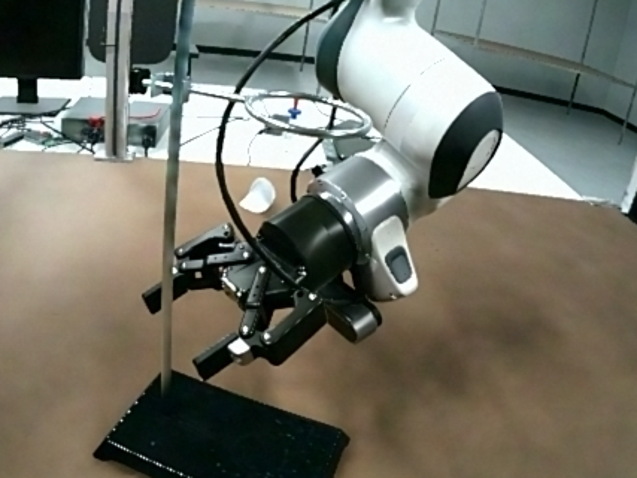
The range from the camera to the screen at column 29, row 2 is 1.157 m.
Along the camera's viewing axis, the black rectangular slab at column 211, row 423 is 0.488 m out.
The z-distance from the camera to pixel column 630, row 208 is 1.283 m.
